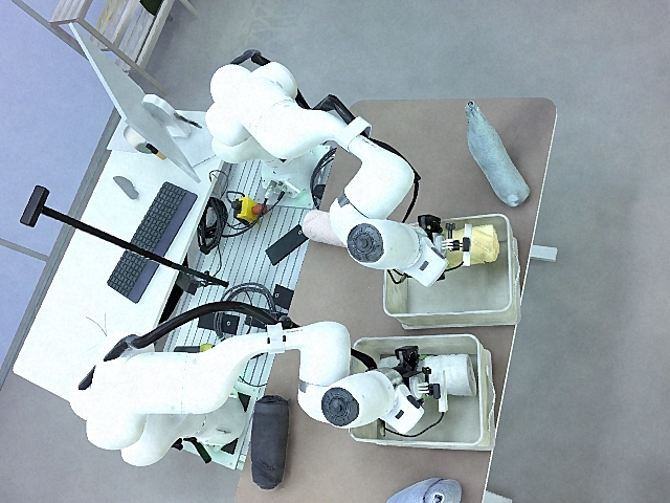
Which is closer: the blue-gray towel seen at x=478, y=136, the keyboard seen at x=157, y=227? The blue-gray towel is closer to the camera.
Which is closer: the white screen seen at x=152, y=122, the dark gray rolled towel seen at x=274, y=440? The dark gray rolled towel is closer to the camera.
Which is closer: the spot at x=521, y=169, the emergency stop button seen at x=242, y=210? The spot at x=521, y=169 is closer to the camera.
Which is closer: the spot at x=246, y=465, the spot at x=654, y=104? The spot at x=246, y=465 is closer to the camera.
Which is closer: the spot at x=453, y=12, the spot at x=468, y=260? The spot at x=468, y=260 is closer to the camera.
